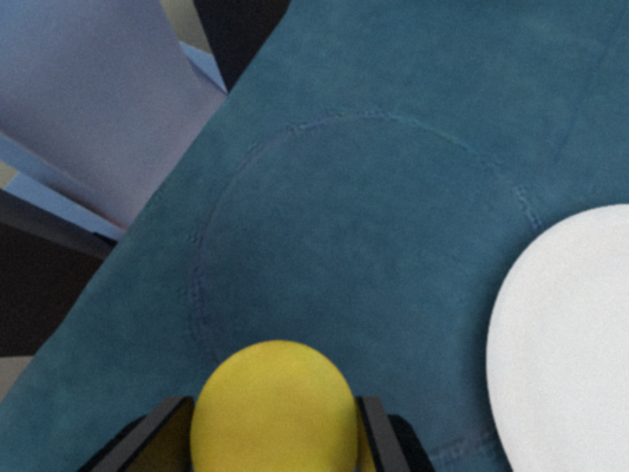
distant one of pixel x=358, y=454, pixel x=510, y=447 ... pixel x=510, y=447
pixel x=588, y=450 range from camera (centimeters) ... 17.6
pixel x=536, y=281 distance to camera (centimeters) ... 18.9
